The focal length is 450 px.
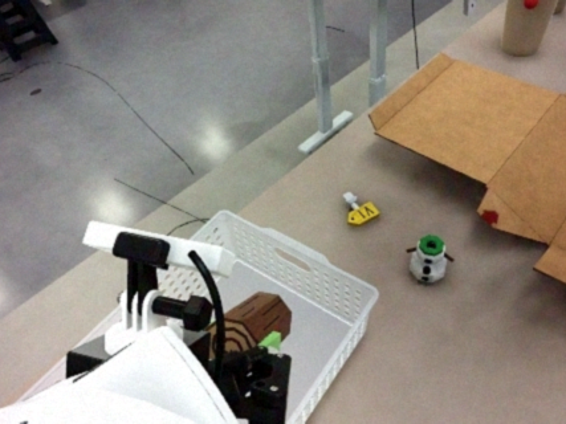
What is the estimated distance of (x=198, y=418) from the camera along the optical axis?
17.1cm

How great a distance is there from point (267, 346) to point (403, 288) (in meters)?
0.217

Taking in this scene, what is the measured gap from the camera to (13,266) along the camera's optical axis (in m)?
1.877

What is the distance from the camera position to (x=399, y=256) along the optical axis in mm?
533

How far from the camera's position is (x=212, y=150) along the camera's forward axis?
2.226 meters

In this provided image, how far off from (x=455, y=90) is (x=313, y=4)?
1.215m

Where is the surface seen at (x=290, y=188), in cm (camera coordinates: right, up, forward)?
(1.2, 3.3, 63.8)

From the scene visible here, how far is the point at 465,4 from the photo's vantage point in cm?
127.8

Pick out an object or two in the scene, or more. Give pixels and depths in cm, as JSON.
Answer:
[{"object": "yellow tag", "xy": [366, 210], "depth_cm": 57.8}, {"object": "snowman", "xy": [432, 268], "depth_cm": 48.5}]

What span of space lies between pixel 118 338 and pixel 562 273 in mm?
425

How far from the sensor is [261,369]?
32.5 cm

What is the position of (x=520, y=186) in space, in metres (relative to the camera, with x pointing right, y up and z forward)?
(0.289, 0.031, 0.533)

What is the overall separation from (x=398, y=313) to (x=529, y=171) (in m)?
0.251

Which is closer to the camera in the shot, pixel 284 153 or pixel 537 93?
pixel 537 93

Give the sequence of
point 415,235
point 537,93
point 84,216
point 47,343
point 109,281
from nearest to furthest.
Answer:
point 415,235 → point 537,93 → point 47,343 → point 109,281 → point 84,216

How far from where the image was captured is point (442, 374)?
1.420 feet

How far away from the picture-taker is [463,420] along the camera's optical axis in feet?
1.320

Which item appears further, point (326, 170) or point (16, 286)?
point (16, 286)
